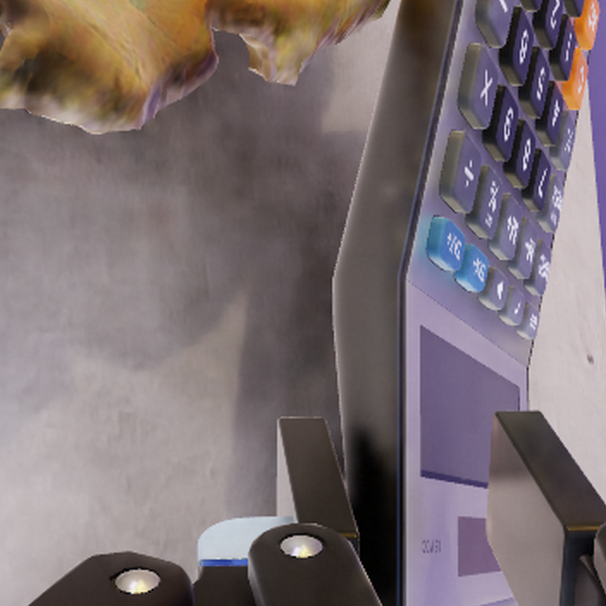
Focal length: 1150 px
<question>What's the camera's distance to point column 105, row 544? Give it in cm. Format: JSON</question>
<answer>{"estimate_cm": 17.5}</answer>
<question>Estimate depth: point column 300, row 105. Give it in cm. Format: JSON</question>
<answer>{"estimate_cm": 23.6}</answer>
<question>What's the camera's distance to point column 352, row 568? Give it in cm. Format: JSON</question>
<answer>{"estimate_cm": 12.1}</answer>
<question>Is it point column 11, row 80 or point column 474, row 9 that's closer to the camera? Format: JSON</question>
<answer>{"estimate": "point column 11, row 80"}</answer>
